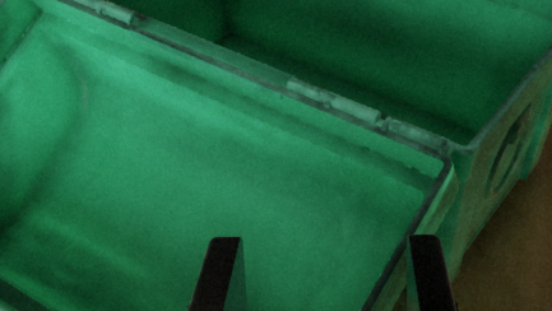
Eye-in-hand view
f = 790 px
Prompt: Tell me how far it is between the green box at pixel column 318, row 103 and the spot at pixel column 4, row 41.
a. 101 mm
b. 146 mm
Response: a

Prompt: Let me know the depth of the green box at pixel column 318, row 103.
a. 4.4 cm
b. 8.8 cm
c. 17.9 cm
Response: c

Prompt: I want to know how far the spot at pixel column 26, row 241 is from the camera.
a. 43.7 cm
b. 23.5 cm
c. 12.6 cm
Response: b

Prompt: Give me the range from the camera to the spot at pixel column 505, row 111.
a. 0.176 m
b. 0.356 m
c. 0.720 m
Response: a

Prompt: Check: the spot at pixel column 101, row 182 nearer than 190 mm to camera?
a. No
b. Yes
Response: a

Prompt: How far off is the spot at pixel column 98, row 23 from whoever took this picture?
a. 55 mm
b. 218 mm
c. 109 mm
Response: b

